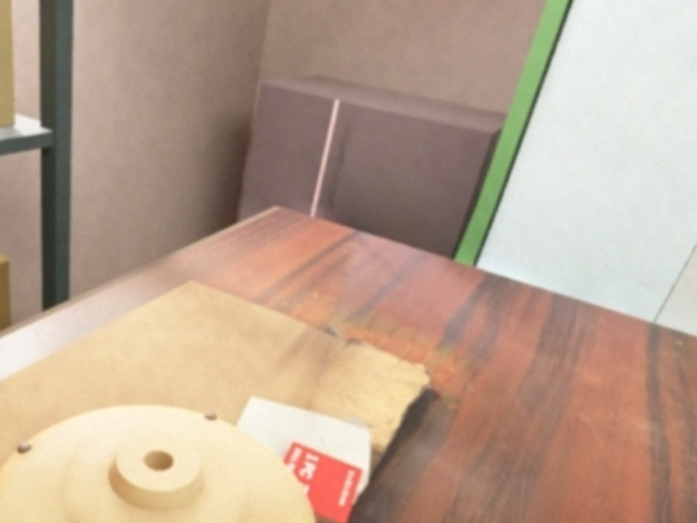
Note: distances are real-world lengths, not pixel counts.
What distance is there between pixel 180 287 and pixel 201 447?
346 mm

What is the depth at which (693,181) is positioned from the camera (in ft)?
3.852

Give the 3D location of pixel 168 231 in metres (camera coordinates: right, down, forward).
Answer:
(-0.535, -0.081, 1.715)

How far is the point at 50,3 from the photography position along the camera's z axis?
730 mm

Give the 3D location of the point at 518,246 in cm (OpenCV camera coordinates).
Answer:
(28.4, -1.7, 128.0)

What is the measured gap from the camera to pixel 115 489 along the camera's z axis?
28.3cm

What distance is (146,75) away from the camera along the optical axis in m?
1.424

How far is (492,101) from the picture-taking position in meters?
1.753

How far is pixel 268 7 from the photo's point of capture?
6.129 ft

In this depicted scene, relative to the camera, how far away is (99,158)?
4.407ft

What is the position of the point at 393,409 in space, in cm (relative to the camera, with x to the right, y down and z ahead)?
(2.8, 12.6, 53.1)

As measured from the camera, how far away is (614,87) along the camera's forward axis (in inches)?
45.97

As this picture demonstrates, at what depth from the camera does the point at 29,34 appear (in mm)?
1070
